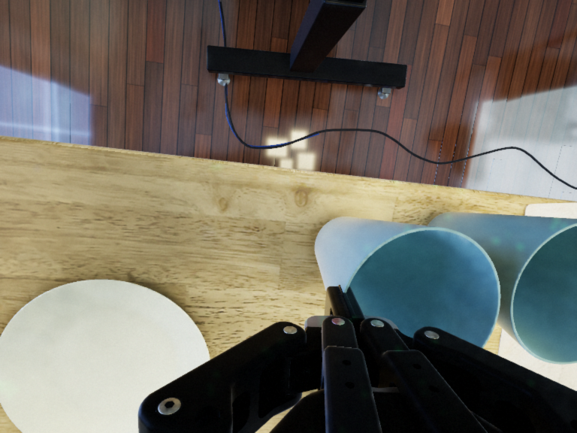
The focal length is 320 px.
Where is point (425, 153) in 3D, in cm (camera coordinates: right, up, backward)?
(52.5, 24.0, -123.3)

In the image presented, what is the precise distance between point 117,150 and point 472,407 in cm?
27.7

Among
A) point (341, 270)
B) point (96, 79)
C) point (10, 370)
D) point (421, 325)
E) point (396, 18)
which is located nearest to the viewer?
point (341, 270)

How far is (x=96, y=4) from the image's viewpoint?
3.312 feet

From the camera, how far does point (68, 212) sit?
0.261 metres

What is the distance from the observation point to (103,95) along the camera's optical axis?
41.73 inches

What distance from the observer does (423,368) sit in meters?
0.091

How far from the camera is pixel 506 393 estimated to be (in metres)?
0.096

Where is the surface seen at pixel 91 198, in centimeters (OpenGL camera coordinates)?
(-16.0, 1.5, -26.1)

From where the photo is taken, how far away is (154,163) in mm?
262

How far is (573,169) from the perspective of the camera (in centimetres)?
132.3

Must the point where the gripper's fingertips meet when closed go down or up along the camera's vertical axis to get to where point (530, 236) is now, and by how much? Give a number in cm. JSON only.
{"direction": "up", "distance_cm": 3.3}

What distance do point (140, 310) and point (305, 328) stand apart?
7.96 inches

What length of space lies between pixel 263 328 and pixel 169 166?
167 millimetres

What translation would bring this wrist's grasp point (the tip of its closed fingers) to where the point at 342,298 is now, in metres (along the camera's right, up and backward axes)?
(0.000, 0.007, 0.018)

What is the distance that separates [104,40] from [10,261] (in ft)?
3.407

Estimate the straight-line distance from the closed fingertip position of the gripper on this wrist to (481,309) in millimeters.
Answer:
82

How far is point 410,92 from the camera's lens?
1.181m

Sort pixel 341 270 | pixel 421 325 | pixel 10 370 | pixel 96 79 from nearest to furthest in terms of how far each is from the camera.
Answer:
pixel 341 270 → pixel 421 325 → pixel 10 370 → pixel 96 79

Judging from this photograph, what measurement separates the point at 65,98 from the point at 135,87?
222 mm

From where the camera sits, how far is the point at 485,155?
1.265 m

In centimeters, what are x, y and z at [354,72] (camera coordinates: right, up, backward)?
(22.0, 48.2, -108.0)

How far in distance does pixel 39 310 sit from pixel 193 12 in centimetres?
108.5

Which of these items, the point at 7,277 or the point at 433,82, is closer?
the point at 7,277

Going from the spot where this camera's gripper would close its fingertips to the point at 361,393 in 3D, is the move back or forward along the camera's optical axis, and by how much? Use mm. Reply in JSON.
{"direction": "back", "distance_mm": 88}

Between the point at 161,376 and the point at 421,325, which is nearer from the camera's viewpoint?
the point at 421,325

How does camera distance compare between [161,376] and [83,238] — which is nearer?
[83,238]
